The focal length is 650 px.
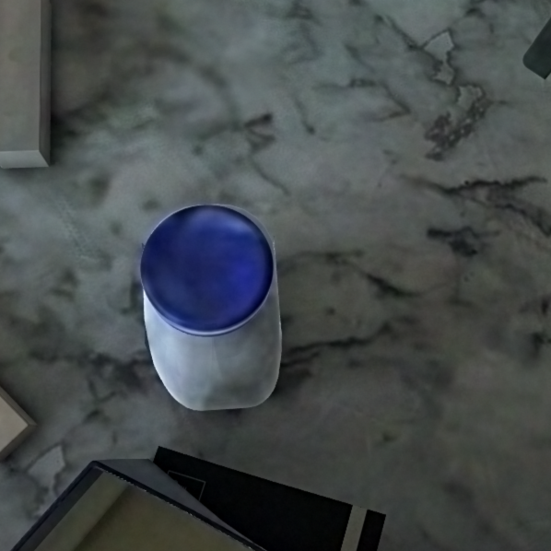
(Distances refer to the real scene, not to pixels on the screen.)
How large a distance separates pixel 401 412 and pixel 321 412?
0.040 meters

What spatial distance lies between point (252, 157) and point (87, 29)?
11.5 cm

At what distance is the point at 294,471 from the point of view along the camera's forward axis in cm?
30.5

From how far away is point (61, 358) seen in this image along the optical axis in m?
0.314

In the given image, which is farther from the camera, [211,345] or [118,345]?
[118,345]

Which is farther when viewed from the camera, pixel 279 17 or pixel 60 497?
pixel 279 17

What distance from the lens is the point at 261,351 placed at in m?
0.214

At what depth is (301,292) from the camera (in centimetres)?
32.9

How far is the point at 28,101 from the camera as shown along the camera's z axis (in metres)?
0.330

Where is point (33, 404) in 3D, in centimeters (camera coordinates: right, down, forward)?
(-11.3, 6.0, 30.8)

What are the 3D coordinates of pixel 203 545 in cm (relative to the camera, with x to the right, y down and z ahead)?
(-3.3, 12.2, 29.2)

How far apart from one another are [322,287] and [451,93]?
0.443 ft

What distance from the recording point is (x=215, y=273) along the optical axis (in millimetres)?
189

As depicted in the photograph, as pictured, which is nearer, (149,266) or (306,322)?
(149,266)

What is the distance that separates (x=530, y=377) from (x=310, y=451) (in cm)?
11.7

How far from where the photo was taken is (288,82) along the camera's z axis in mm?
362

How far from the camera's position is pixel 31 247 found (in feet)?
1.078

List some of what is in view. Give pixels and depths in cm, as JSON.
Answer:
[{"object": "light grey rectangular block", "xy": [11, 41], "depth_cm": 33.9}]
